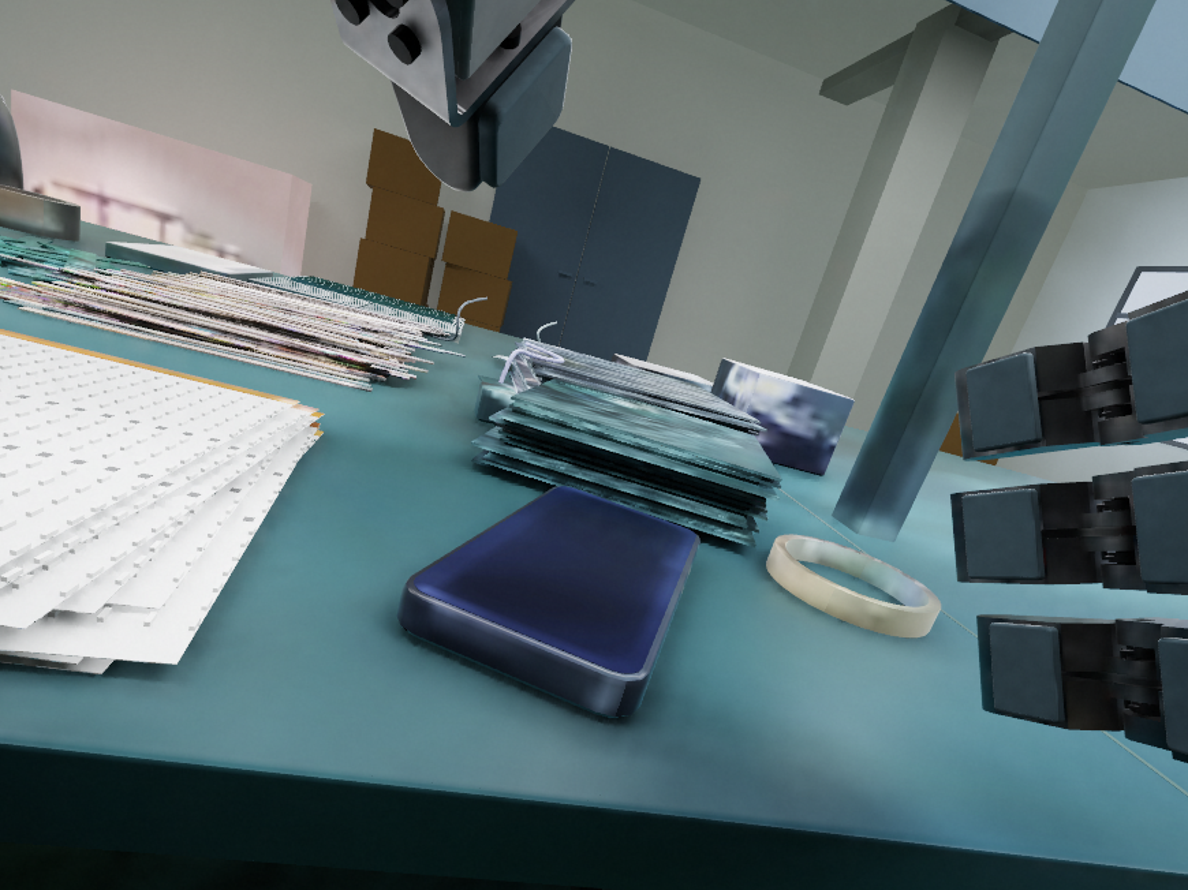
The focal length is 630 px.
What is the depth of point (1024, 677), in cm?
15.2
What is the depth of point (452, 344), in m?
0.878
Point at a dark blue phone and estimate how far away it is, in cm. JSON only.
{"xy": [496, 599], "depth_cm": 19.8}
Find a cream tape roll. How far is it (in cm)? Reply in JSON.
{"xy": [855, 565], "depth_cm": 37.5}
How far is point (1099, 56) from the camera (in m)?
0.381
